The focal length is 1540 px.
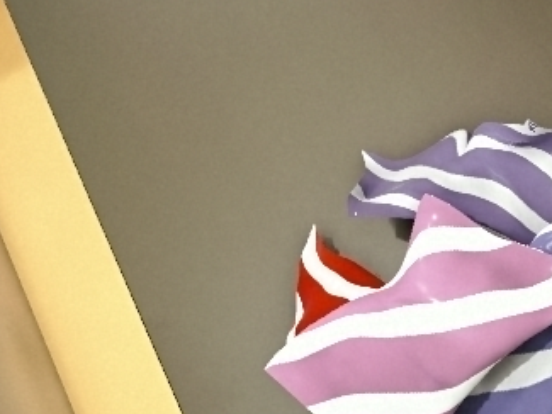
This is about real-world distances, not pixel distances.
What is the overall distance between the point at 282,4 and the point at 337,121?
2.53 inches

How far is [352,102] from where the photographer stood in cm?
71.8

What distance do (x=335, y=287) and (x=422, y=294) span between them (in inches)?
3.00

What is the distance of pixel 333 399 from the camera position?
2.138 ft

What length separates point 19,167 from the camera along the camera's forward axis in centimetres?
95.0

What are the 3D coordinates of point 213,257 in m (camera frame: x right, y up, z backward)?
(-0.029, -0.023, -0.723)

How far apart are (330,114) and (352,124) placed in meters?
0.012

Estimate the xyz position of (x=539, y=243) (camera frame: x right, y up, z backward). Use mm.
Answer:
(109, -15, -635)

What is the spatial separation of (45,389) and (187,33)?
253 millimetres

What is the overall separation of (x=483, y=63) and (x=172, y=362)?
20.0 cm

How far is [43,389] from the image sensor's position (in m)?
0.886

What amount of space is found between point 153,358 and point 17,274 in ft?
0.335

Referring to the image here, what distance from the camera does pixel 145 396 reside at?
0.905 m

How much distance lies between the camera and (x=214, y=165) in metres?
0.731

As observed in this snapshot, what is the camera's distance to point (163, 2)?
2.467 feet

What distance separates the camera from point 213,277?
2.368 ft

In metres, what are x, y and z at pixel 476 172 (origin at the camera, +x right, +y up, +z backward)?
(0.086, 0.015, -0.661)

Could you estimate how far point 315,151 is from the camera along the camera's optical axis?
2.358 ft
